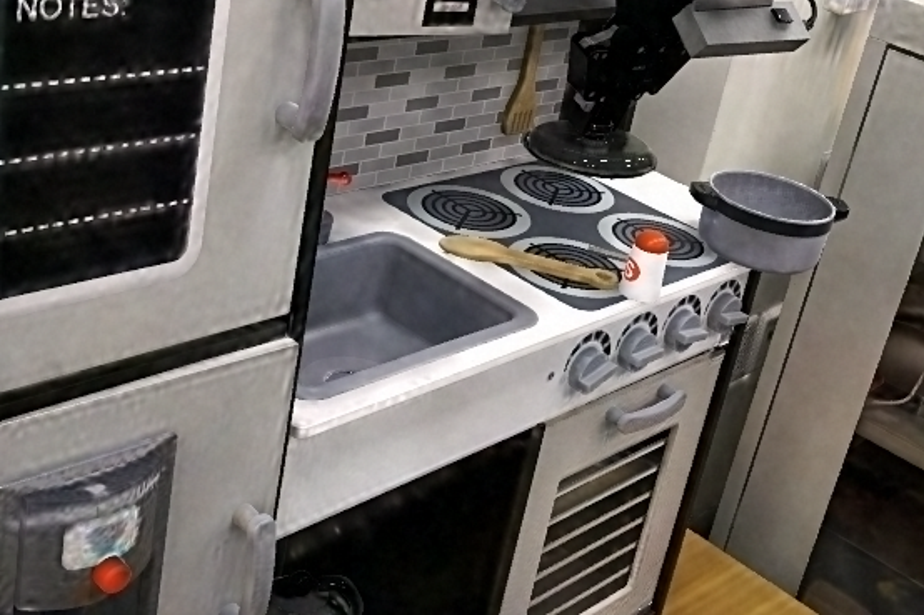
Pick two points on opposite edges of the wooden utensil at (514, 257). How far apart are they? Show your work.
Real size ≈ 15.8 cm
Edge pixels: (440, 240), (618, 281)
Size in pixels = √((618 − 440)² + (281 − 240)²) = 183 px
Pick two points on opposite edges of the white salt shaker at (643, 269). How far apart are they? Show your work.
Real size ≈ 6.2 cm
Edge pixels: (637, 301), (651, 230)
Size in pixels = √((651 − 637)² + (301 − 230)²) = 72 px
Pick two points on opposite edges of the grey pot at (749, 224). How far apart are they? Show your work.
Real size ≈ 13.0 cm
Edge pixels: (694, 199), (825, 242)
Size in pixels = √((825 − 694)² + (242 − 199)²) = 138 px
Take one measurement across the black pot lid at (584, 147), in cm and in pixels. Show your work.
Real size ≈ 11.2 cm
Edge pixels: (525, 147), (648, 147)
Size in pixels = 648 − 525 = 123 px
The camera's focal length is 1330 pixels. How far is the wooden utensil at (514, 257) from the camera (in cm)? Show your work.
Depth = focal length × real size / size in pixels = 1330 × 15.8 / 183 = 114.8 cm
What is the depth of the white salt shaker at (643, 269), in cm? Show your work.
Depth = focal length × real size / size in pixels = 1330 × 6.2 / 72 = 114.5 cm
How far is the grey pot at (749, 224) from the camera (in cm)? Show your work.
Depth = focal length × real size / size in pixels = 1330 × 13.0 / 138 = 125.3 cm
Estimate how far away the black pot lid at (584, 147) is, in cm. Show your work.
Depth = focal length × real size / size in pixels = 1330 × 11.2 / 123 = 121.1 cm
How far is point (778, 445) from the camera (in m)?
1.77
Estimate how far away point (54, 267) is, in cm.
67.1
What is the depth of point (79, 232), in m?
0.67
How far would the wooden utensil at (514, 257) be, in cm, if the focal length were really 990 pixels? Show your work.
Depth = focal length × real size / size in pixels = 990 × 15.8 / 183 = 85.5 cm
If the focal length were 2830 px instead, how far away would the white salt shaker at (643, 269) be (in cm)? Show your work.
Depth = focal length × real size / size in pixels = 2830 × 6.2 / 72 = 243.7 cm
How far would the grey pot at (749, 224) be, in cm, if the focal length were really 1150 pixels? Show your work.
Depth = focal length × real size / size in pixels = 1150 × 13.0 / 138 = 108.3 cm
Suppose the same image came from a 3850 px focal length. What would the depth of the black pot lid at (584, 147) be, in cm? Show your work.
Depth = focal length × real size / size in pixels = 3850 × 11.2 / 123 = 350.6 cm
